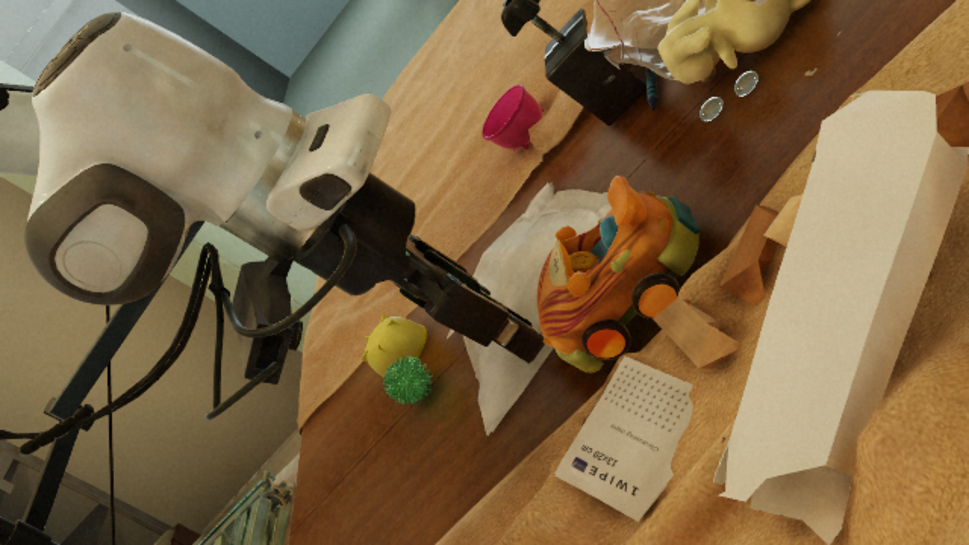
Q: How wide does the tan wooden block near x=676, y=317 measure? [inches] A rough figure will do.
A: 1 inch
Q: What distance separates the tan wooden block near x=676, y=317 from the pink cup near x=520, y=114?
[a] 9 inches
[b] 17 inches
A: b
